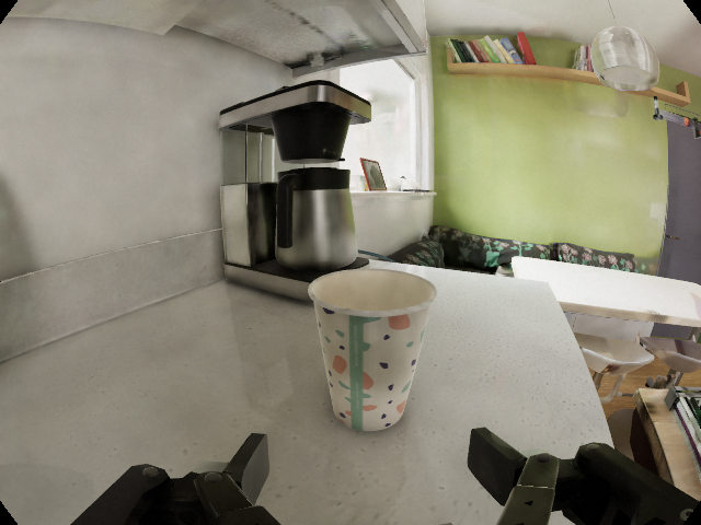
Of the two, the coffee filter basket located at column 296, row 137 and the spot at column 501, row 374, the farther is the coffee filter basket located at column 296, row 137.
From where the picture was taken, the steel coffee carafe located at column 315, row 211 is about 0.46 metres away.
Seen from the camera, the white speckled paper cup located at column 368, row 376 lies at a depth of 0.18 metres.
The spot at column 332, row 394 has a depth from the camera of 0.21 metres.
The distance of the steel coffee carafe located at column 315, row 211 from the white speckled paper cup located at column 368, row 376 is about 0.33 metres.
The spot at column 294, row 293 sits 0.46 metres from the camera.
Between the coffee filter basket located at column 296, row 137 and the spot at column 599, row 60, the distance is 1.43 metres.
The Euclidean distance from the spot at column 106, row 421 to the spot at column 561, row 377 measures 0.44 metres.
